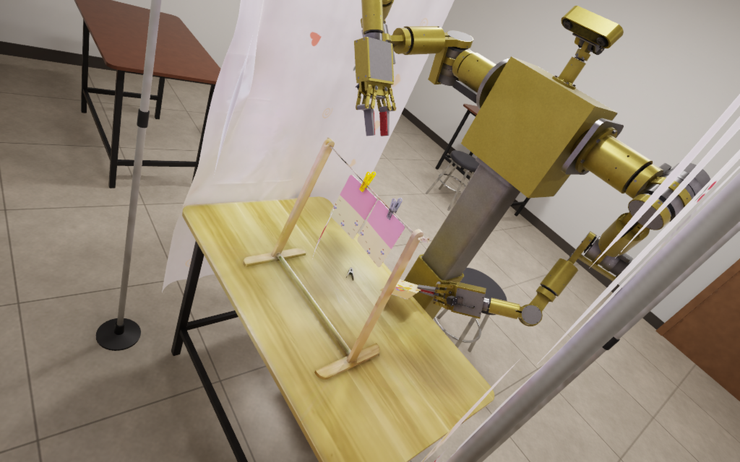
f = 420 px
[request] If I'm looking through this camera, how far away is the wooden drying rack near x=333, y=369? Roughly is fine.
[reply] ~4 feet
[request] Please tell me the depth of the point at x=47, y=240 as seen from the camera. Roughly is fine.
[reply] ~6 feet
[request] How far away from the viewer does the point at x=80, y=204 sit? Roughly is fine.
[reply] ~7 feet
